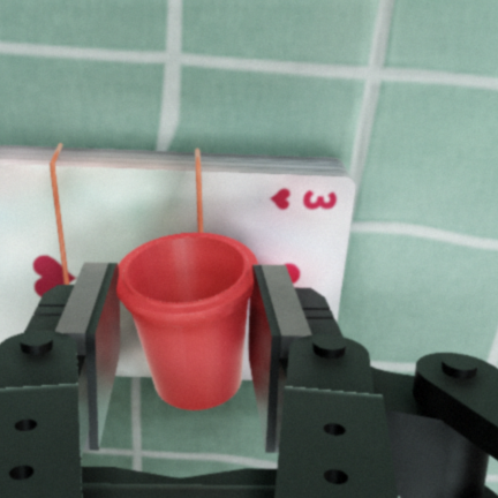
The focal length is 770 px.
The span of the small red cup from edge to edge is 2.5 centimeters.
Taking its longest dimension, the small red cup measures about 3.8 centimeters.
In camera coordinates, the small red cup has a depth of 17.4 centimeters.
